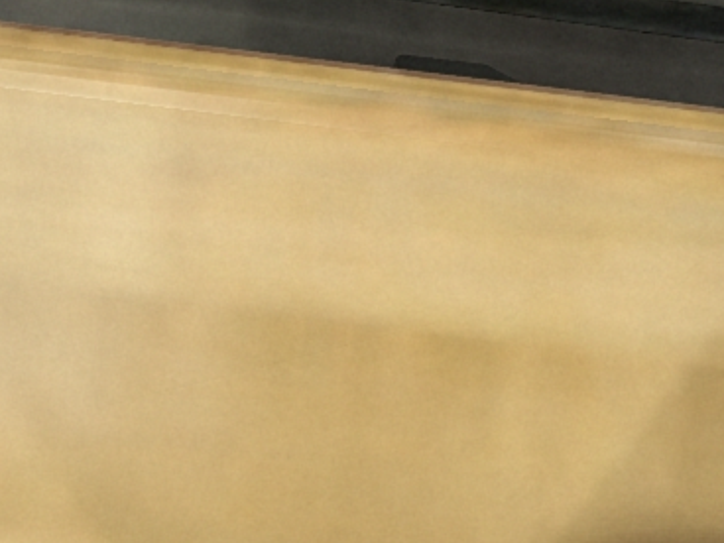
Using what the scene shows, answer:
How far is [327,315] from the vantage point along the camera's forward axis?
0.829 ft

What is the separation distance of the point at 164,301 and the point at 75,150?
1.8 cm

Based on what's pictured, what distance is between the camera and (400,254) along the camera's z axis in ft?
0.826

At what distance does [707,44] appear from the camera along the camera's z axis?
1.231m

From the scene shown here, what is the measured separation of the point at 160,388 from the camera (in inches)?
9.99

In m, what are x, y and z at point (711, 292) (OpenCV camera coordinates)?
(0.036, 0.002, 0.252)

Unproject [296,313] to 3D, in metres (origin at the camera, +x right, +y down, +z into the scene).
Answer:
(-0.007, 0.004, 0.253)

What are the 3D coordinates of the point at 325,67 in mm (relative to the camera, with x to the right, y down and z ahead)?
(-4, -21, 255)

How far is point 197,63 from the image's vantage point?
0.828ft

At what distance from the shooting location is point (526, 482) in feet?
0.834

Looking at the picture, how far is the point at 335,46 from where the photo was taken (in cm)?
123.3

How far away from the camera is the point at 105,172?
0.251 metres

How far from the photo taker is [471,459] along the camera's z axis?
254mm
